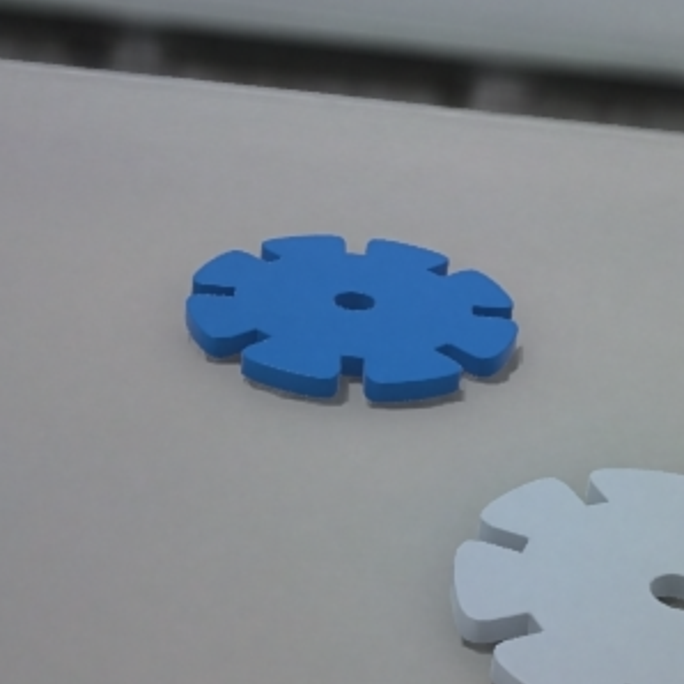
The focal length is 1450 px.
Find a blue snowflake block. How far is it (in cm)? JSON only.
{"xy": [437, 329], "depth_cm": 14.2}
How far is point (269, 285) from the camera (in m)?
0.146
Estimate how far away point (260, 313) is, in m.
0.141
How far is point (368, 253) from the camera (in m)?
0.157
